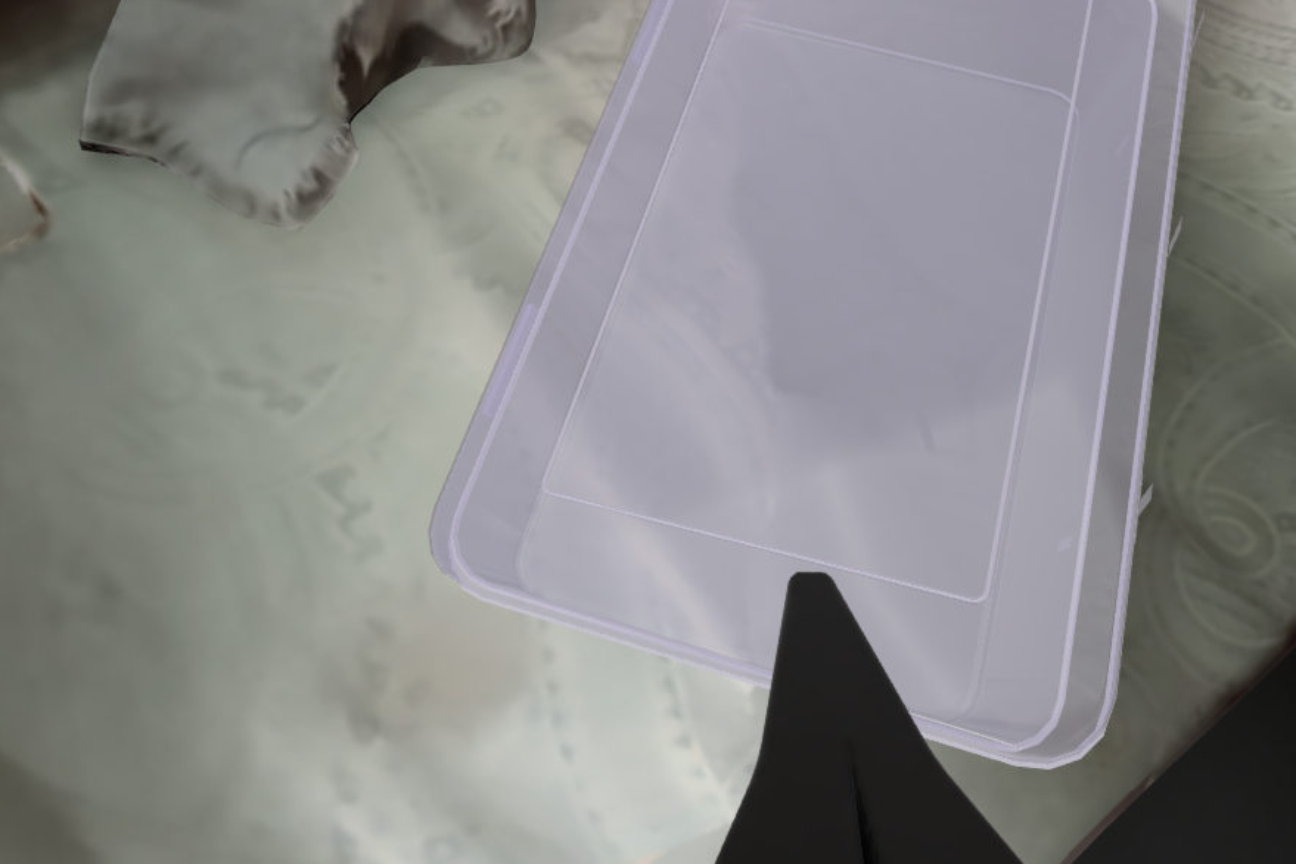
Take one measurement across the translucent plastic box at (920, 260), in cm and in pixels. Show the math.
Physical span ≈ 10.0 cm
Opposite edges: (584, 156), (1158, 334)
Span in pixels = sqrt((1158 - 584)^2 + (334 - 156)^2) = 601 px
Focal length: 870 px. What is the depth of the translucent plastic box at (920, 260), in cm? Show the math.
Depth = focal length * physical span / span in pixels = 870 * 10.0 / 601 = 14.5 cm
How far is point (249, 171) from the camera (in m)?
0.203
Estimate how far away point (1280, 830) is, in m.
0.361
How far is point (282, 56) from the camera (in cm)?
19.5
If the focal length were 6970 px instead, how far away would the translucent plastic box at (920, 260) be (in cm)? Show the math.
Depth = focal length * physical span / span in pixels = 6970 * 10.0 / 601 = 116.0 cm
